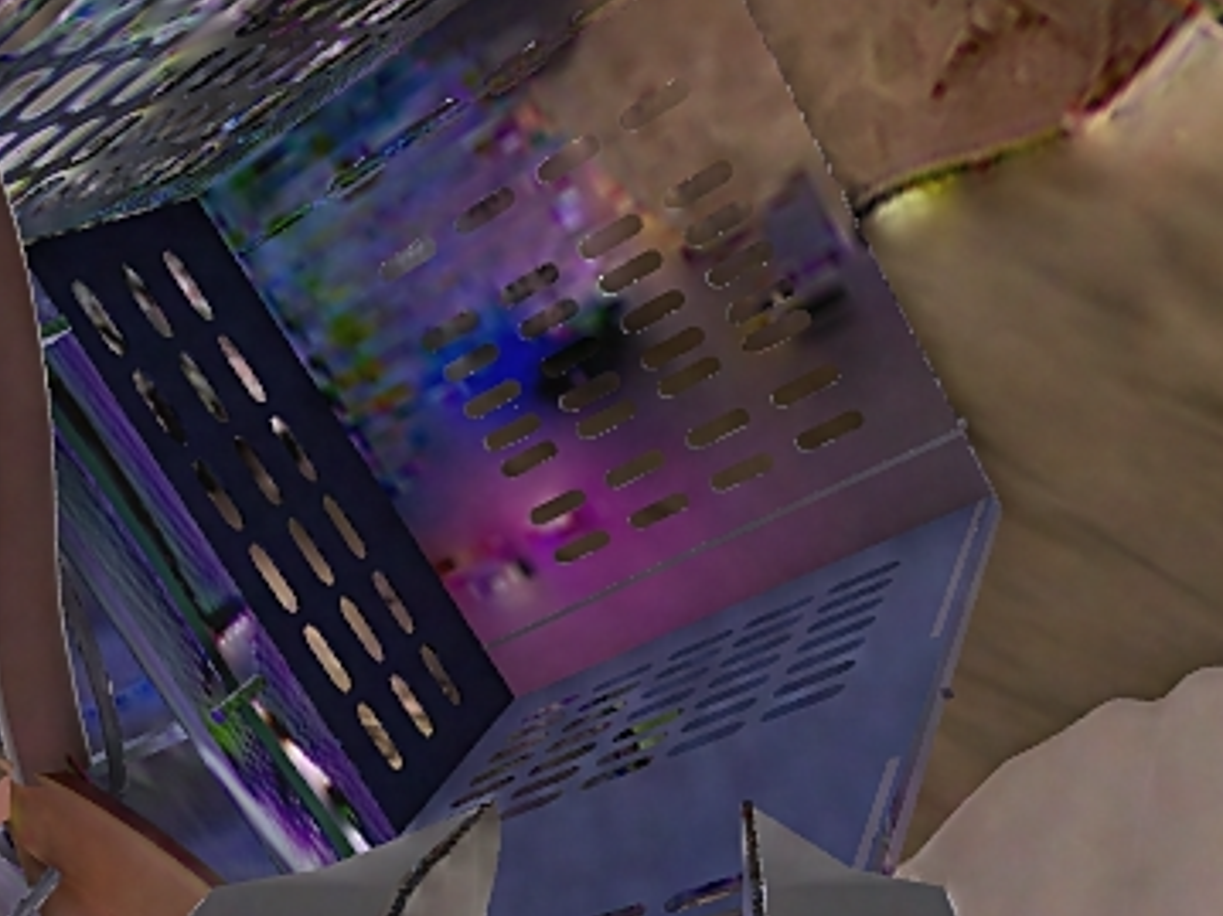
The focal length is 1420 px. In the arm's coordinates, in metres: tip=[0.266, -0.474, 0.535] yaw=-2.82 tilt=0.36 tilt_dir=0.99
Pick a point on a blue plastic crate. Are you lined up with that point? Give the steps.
Blue plastic crate: at (257, 764)
Spot straight below the gripper: (1065, 115)
Offset right in the image ≈ -0.077 m
Offset up in the image ≈ -0.041 m
Image right, in the arm's axes = (cos(yaw), sin(yaw)) = (cos(-2.82), sin(-2.82)) = (-0.949, -0.316)
Image up, in the arm's axes = (-sin(yaw), cos(yaw)) = (0.316, -0.949)
Move = offset right × image right + offset up × image up = -0.077 × (-0.949, -0.316) + (-0.041) × (0.316, -0.949) = (0.060, 0.063) m
Target = tip + move = (0.266, -0.474) + (0.060, 0.063) = (0.326, -0.411) m
Distance to move = √(0.060² + 0.063²) = 0.087 m
Lined up (within 0.02 m)? 0.087 ≥ 0.02, so no
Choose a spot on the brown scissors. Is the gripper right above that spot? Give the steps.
Brown scissors: at (141, 887)
Spot straight below the gripper: (1065, 115)
Offset right in the image ≈ -0.091 m
Offset up in the image ≈ -0.057 m
Image right, in the arm's axes = (cos(yaw), sin(yaw)) = (cos(-2.82), sin(-2.82)) = (-0.949, -0.316)
Image up, in the arm's axes = (-sin(yaw), cos(yaw)) = (0.316, -0.949)
Move = offset right × image right + offset up × image up = -0.091 × (-0.949, -0.316) + (-0.057) × (0.316, -0.949) = (0.068, 0.083) m
Target = tip + move = (0.266, -0.474) + (0.068, 0.083) = (0.334, -0.391) m
Distance to move = √(0.068² + 0.083²) = 0.107 m
Lined up (within 0.02 m)? 0.107 ≥ 0.02, so no
